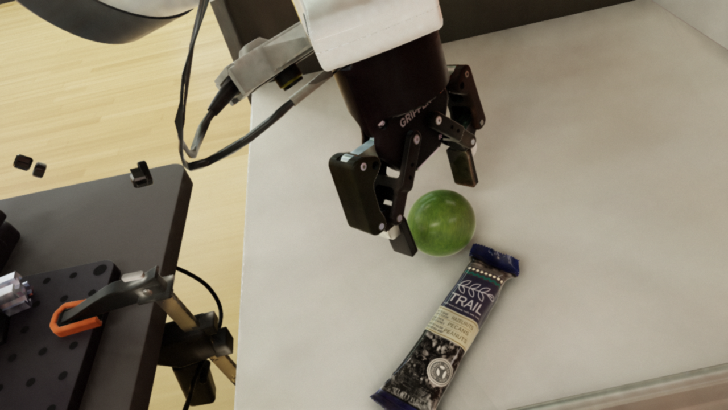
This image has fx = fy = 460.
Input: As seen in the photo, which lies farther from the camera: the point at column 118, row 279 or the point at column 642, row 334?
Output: point at column 118, row 279
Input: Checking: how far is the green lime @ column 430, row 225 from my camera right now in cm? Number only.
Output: 37.7
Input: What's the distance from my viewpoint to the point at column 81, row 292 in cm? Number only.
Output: 40.5
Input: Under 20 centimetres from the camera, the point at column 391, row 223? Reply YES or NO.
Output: NO
